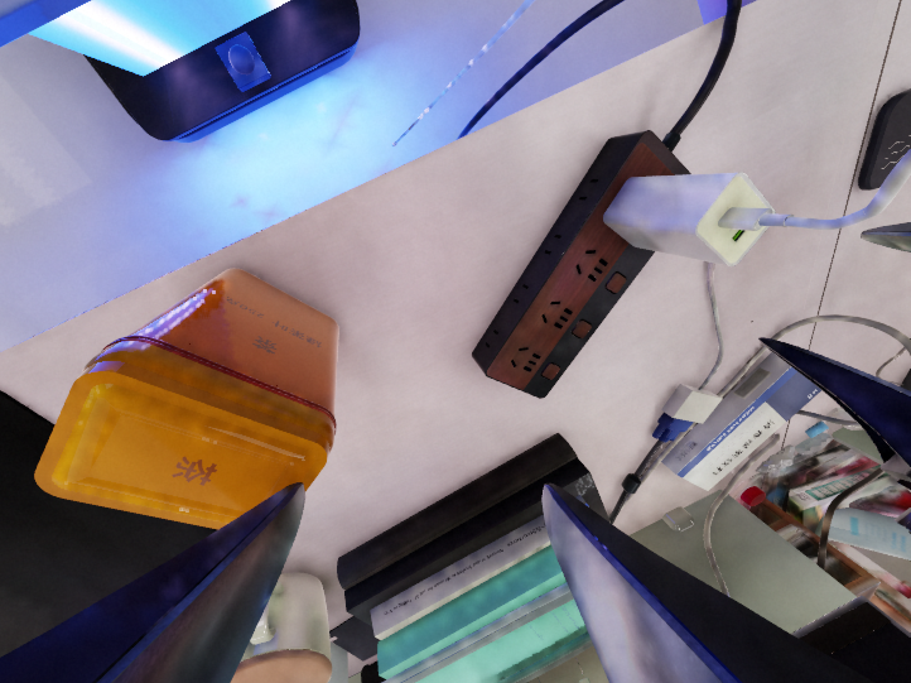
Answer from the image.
What's the range from the camera to the black box at (549, 450)? (in mm) -> 331
If the jaws kept going straight ahead, would they pass within 40 millimetres of the yellow tin box at (254, 336)? Yes or no? -> No.
Sideways distance, fingertips to the power strip at (588, 275)? (in mm) -> right by 124
From the wrist camera view, how far is the turquoise book at (519, 587) from the fingertips? (in mm) -> 264
Figure out the distance from the fingertips to the point at (245, 274). (in mm) -> 173
Give me the side offset to the black box at (549, 450), measured from the fingertips. (in mm) -> right by 130
